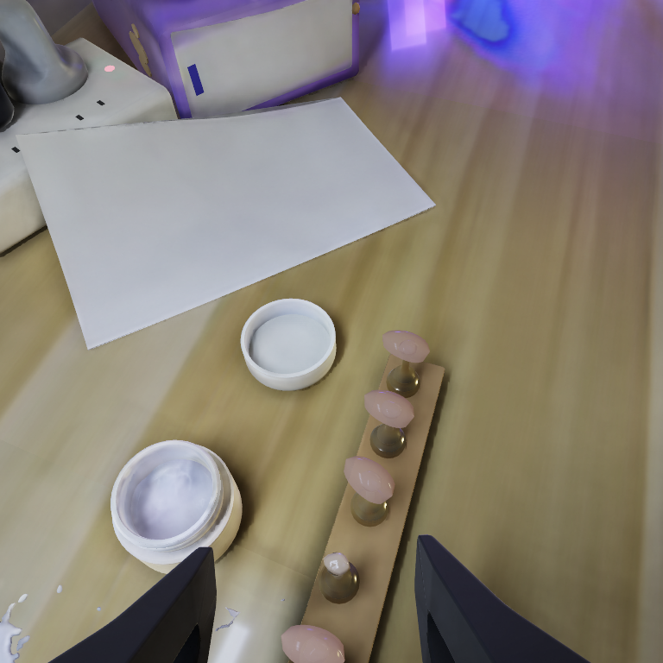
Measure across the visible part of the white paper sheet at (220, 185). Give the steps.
True size ≈ 15.1 cm
Edge pixels: (52, 242), (372, 134)
Apparent size = √((372 − 52)² + (242 − 134)²) = 338 px
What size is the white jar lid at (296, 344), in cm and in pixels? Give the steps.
True size ≈ 3.3 cm
Edge pixels: (241, 344), (335, 344)
Apparent size = 335 − 241 = 94 px
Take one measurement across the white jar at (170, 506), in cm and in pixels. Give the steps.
True size ≈ 3.4 cm
Edge pixels: (112, 521), (238, 489)
Apparent size = √((238 − 112)² + (521 − 489)²) = 130 px
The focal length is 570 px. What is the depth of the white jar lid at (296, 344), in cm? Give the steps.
Distance from the camera = focal length × true size / apparent size = 570 × 3.3 / 94 = 20.0 cm
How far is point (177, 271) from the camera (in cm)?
22.8
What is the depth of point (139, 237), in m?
0.232
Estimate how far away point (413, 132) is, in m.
0.275
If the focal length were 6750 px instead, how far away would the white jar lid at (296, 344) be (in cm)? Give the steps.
Distance from the camera = focal length × true size / apparent size = 6750 × 3.3 / 94 = 237.0 cm
